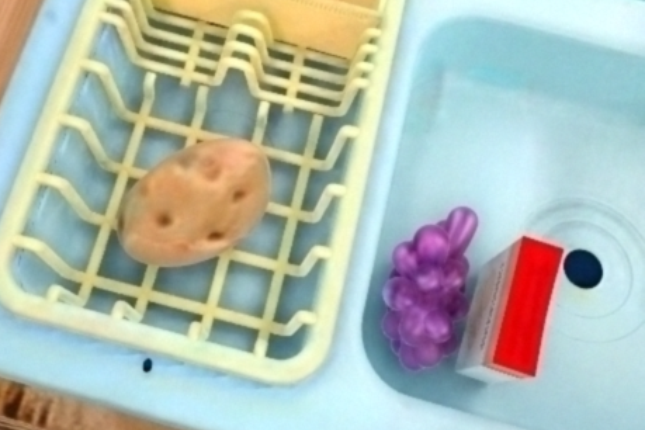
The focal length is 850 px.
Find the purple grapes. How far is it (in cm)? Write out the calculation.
Position in the image: (420, 298)
Endpoints: (418, 370), (433, 225)
Apparent size = sqrt((433 - 418)^2 + (370 - 225)^2) = 146 px
Real size ≈ 5.9 cm
Distance = focal length * real size / apparent size = 850 * 5.9 / 146 = 34.3 cm
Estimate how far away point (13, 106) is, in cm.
33.9
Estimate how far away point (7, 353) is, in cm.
30.5
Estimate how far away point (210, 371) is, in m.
0.306
